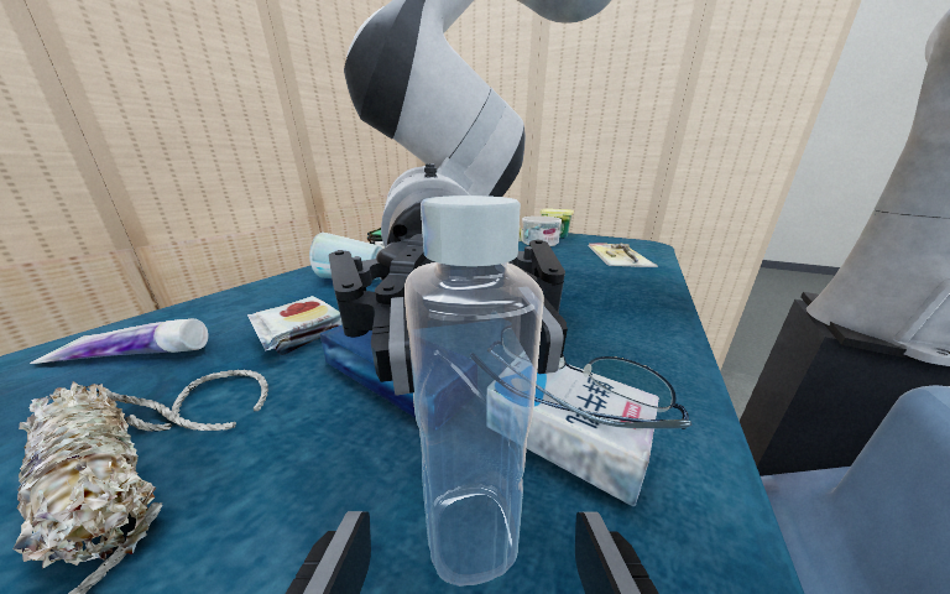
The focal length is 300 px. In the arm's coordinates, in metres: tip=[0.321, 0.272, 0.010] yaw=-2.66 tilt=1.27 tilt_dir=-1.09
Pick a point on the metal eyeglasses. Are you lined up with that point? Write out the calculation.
Metal eyeglasses: pixel (647, 395)
Going straight down, the gripper lands: below the image
Offset right in the image ≈ 0.112 m
Offset up in the image ≈ 0.087 m
Image right, in the arm's axes = (cos(yaw), sin(yaw)) = (cos(-2.66), sin(-2.66)) = (-0.886, -0.463)
Image up, in the arm's axes = (-sin(yaw), cos(yaw)) = (0.463, -0.886)
Move = offset right × image right + offset up × image up = 0.112 × (-0.886, -0.463) + 0.087 × (0.463, -0.886) = (-0.059, -0.129) m
Target = tip + move = (0.321, 0.272) + (-0.059, -0.129) = (0.262, 0.143) m
Length of the move = √((-0.059)² + (-0.129)²) = 0.142 m
Lined up (within 0.02 m)? 0.142 ≥ 0.02, so no
